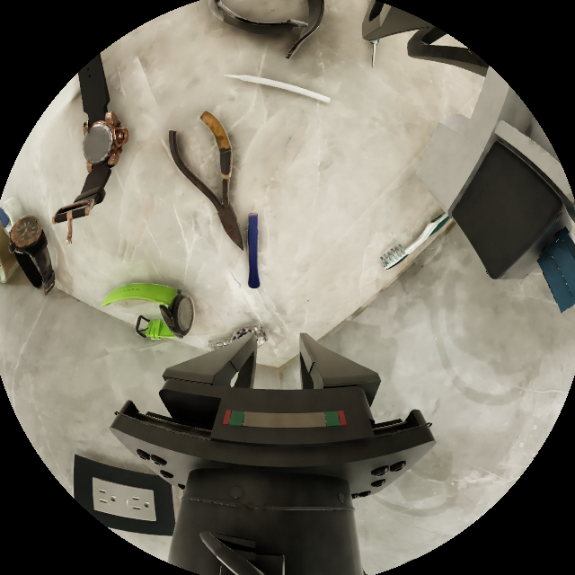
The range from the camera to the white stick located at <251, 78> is 8.6 cm.
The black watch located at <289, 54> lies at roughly 7.0 cm from the camera.
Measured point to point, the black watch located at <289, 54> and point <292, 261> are 18.3 cm apart.
